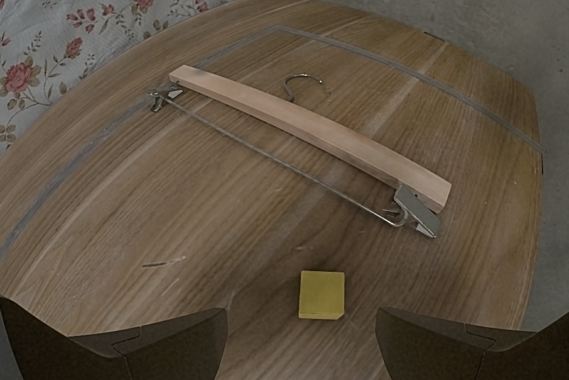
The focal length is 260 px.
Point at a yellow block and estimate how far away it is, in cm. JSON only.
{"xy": [323, 304], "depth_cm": 13.8}
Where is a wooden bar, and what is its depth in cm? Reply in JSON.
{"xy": [360, 153], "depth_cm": 21.0}
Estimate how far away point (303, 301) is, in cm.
14.0
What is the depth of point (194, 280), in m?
0.17
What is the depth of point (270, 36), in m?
0.38
